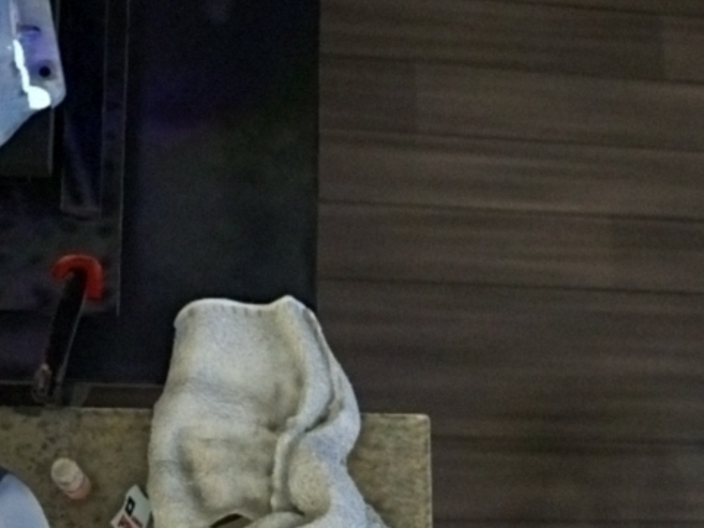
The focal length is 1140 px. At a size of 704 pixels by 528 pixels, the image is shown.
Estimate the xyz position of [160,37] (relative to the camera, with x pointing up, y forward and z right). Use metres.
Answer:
(0.182, 0.934, -0.154)

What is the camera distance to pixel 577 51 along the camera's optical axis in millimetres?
1963

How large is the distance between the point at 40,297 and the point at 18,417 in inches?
3.51

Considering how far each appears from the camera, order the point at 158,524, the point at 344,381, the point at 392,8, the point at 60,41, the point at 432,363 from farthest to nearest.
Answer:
the point at 392,8, the point at 432,363, the point at 60,41, the point at 344,381, the point at 158,524

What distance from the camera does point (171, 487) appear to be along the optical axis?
0.77 metres

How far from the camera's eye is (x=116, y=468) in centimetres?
82.7

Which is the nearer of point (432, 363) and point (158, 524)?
point (158, 524)

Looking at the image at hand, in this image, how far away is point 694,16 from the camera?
201.8 centimetres

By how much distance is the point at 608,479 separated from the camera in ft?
5.77

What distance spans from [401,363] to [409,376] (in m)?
0.02

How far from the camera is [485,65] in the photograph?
192.9 cm

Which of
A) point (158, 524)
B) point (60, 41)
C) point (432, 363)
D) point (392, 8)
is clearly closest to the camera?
point (158, 524)

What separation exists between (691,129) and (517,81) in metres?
0.31

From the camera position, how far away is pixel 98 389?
1.68 m

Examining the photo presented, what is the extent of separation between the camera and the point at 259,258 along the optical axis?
2.936ft

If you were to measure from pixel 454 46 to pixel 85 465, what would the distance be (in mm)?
1270

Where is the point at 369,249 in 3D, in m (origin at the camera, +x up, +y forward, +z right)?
(0.023, 1.806, 0.028)

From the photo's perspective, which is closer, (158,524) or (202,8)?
(158,524)

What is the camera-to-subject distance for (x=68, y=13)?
2.994ft

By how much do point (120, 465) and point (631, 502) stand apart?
112.8 cm

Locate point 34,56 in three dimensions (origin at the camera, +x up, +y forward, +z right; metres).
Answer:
(0.150, 0.840, -0.229)

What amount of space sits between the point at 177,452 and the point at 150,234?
182 millimetres
